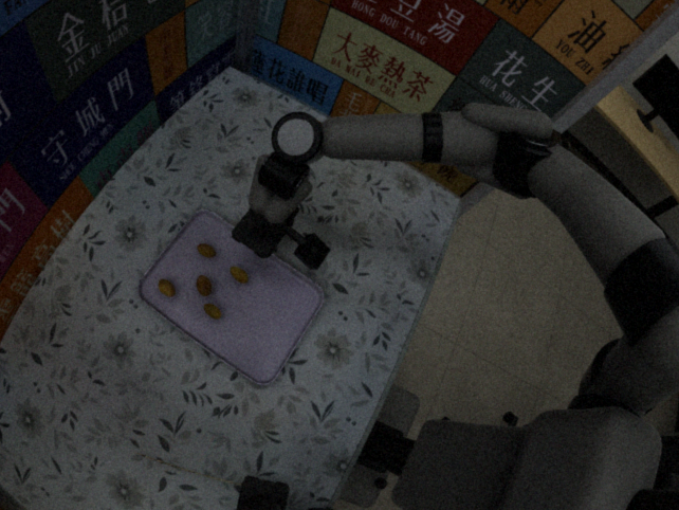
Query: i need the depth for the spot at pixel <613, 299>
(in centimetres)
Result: 23.5
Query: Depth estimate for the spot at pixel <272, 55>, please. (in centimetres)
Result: 80.1
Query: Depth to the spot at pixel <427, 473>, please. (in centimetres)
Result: 44.9
